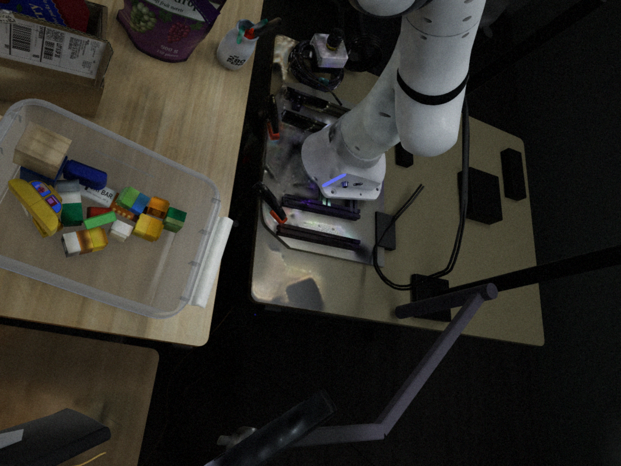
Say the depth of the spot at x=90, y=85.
77.9 centimeters.
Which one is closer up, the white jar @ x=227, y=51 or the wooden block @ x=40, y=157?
The wooden block.
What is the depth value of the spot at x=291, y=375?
187.1 centimeters.
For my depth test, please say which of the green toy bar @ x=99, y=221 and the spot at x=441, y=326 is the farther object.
The spot at x=441, y=326.
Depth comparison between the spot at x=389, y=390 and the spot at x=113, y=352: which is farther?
The spot at x=389, y=390.
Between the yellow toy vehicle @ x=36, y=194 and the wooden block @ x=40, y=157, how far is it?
5.9 centimeters.
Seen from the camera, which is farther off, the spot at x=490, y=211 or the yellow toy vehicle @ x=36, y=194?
The spot at x=490, y=211.
